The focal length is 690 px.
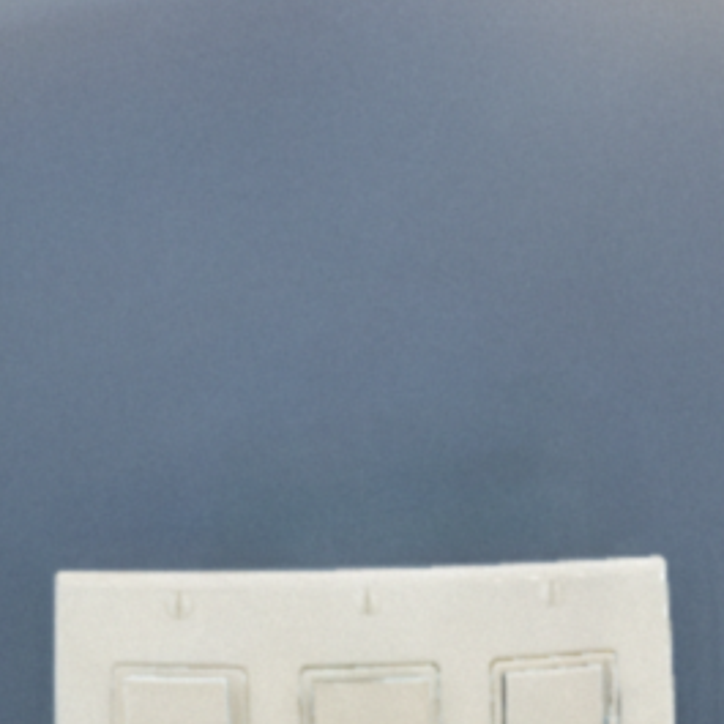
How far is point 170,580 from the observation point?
15.9 centimetres

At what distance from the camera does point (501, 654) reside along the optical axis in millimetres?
153

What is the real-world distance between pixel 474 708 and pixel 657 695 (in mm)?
49

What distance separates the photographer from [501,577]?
0.161 m

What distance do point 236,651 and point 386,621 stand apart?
3.7cm

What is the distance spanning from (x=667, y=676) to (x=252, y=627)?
0.107m

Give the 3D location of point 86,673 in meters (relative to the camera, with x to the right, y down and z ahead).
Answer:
(-0.068, 0.075, 0.148)

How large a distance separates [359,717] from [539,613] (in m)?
0.051

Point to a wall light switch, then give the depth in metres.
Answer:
(280, 627), 0.155 metres

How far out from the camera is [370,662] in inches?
5.98

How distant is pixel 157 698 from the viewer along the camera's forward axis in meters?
0.143

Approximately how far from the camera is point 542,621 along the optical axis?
0.514ft

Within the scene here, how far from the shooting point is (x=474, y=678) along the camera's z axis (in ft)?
0.495

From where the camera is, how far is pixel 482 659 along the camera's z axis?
153mm

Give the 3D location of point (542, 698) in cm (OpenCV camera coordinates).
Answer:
(4.4, 7.9, 14.8)
